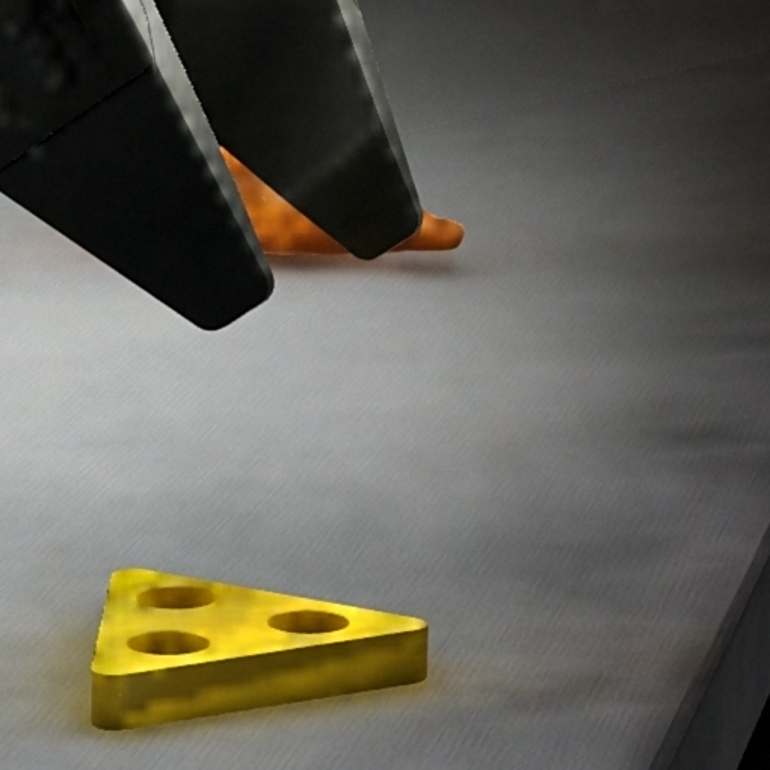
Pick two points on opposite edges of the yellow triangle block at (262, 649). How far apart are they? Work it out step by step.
Physical span ≈ 4.8 cm
Edge pixels: (95, 649), (428, 649)
Apparent span = 428 - 95 = 333 px
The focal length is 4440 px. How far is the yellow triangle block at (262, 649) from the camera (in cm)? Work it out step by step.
Depth = focal length · physical span / apparent span = 4440 · 4.8 / 333 = 64.0 cm
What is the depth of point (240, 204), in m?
0.579
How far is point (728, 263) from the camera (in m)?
0.890
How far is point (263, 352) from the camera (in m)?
0.818
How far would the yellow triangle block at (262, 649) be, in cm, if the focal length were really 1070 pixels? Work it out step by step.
Depth = focal length · physical span / apparent span = 1070 · 4.8 / 333 = 15.4 cm
